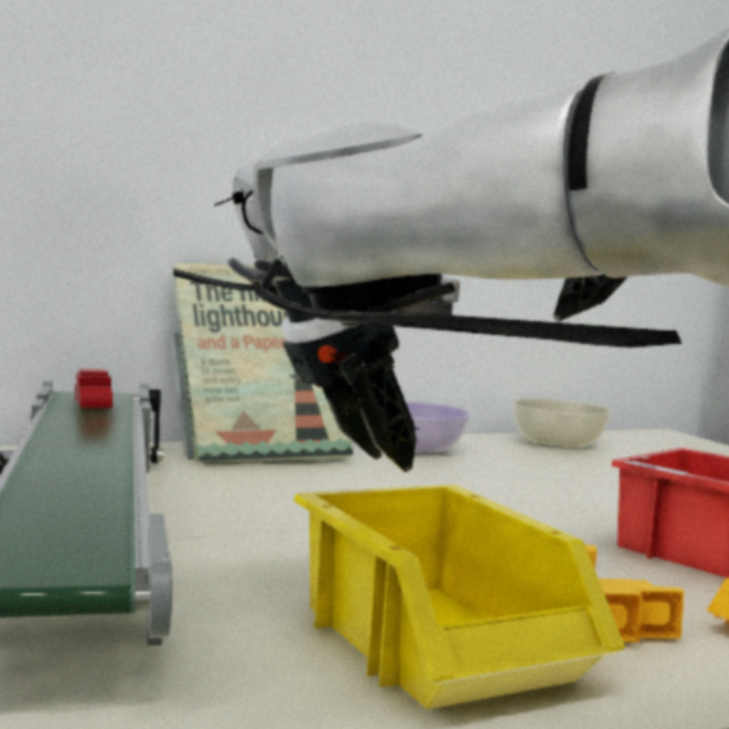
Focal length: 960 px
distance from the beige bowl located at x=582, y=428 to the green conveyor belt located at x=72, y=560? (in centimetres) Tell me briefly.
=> ~84.9 cm
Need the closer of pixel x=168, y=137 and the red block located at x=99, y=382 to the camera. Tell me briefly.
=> Going with the red block located at x=99, y=382.
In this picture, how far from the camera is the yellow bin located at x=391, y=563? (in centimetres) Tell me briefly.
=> About 49.2 cm.
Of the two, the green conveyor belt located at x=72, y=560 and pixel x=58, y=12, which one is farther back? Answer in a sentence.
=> Pixel x=58, y=12 is more distant.
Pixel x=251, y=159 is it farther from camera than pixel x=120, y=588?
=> Yes
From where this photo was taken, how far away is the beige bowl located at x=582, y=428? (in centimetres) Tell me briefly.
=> 122.4 cm or so.
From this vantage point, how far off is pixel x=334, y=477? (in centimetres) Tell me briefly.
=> About 100.6 cm from the camera.
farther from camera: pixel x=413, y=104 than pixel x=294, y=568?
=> Yes
